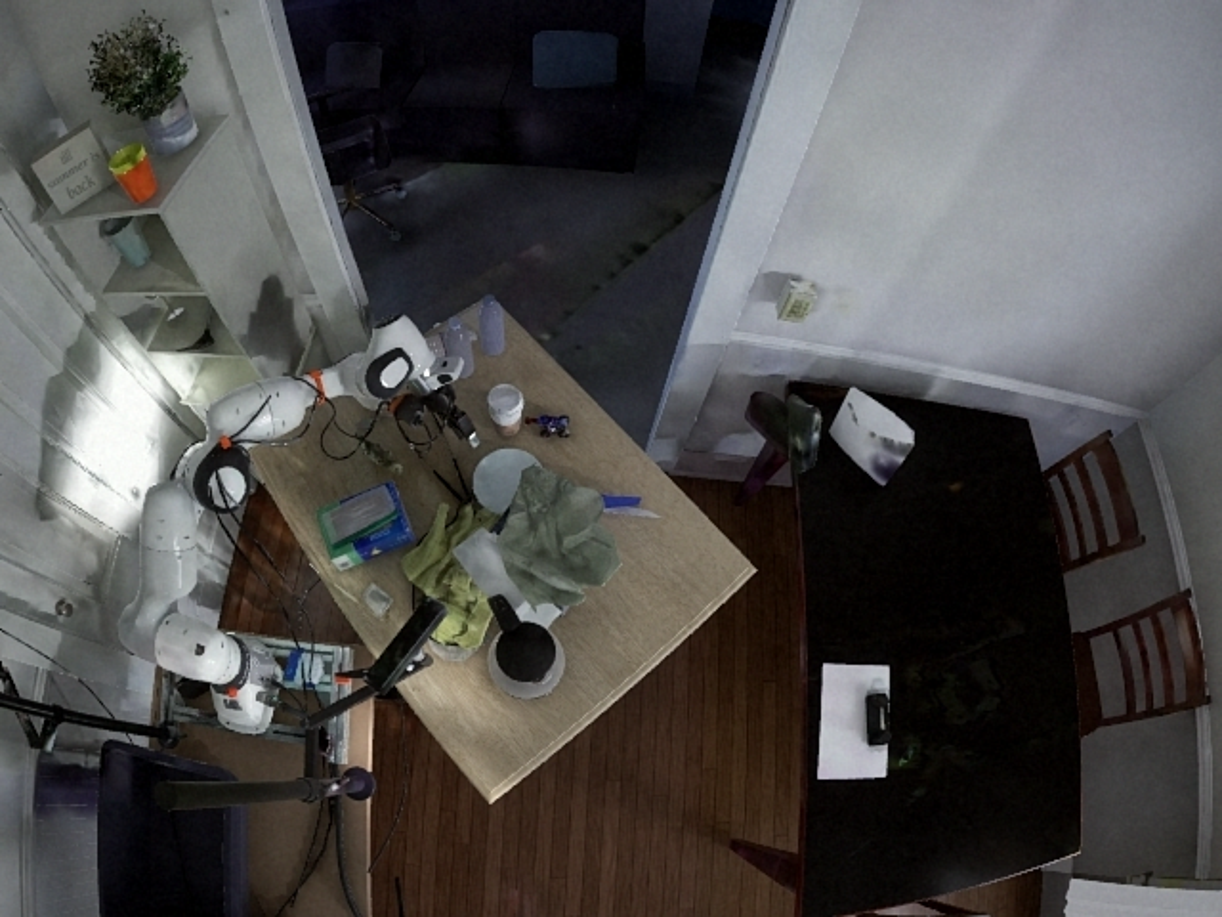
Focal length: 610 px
> Using depth, how far is the grey green cloth at (537, 560) from the office chair at (367, 153) (inches)?
94.2 inches
> I'm curious how wide the grey green cloth at (537, 560) is. Measure in inches.
7.6 inches
